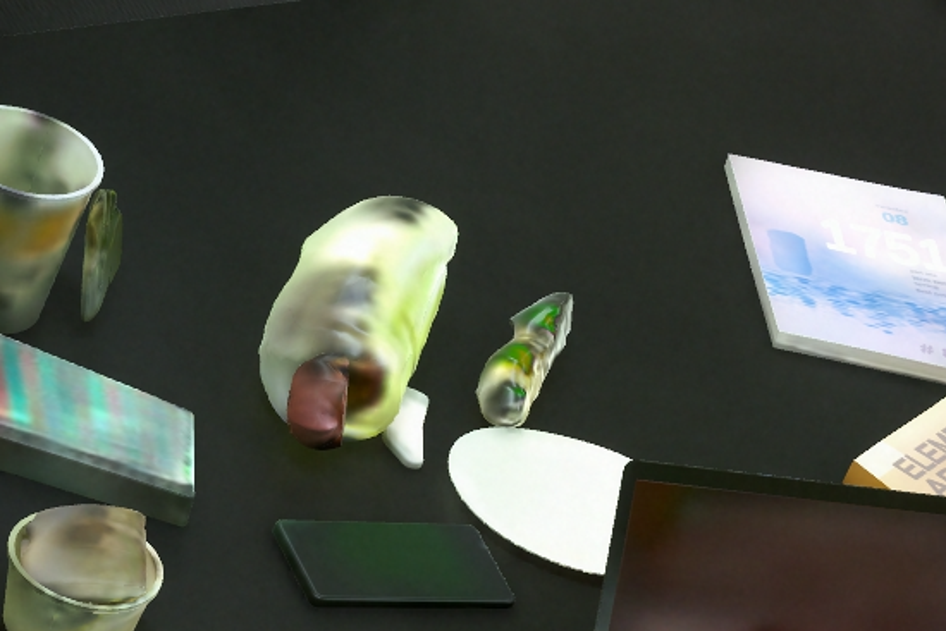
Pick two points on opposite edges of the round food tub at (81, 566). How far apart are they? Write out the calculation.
Actual span ≈ 10.8 cm
Edge pixels: (7, 581), (158, 589)
Span in pixels = √((158 − 7)² + (589 − 581)²) = 151 px
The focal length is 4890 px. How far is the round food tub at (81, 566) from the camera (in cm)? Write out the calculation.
Distance = focal length × actual span / span in pixels = 4890 × 10.8 / 151 = 349.7 cm
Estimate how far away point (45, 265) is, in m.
3.80
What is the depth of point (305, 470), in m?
3.81
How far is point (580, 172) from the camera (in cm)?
432.3
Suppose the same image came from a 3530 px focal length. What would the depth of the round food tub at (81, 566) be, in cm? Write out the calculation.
Distance = focal length × actual span / span in pixels = 3530 × 10.8 / 151 = 252.5 cm
